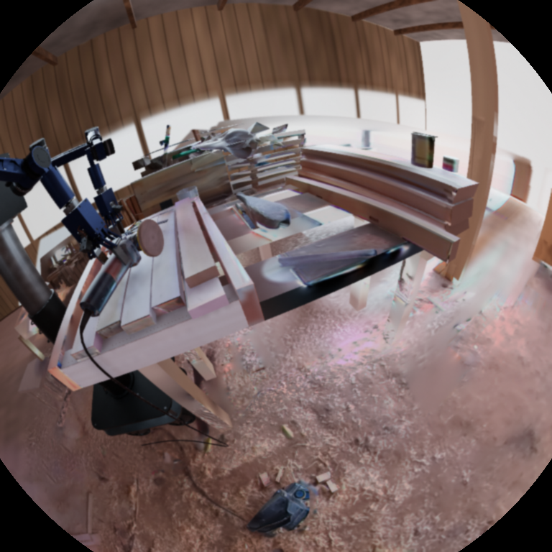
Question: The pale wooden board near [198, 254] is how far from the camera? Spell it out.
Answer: Four hundred eighty-nine millimetres.

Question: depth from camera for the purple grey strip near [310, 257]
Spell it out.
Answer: Six hundred fourteen millimetres.

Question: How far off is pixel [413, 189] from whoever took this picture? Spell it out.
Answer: Six hundred eighty millimetres.

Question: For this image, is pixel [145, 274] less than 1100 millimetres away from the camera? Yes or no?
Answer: Yes.

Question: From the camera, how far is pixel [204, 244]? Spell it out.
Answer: Five hundred twenty-one millimetres.

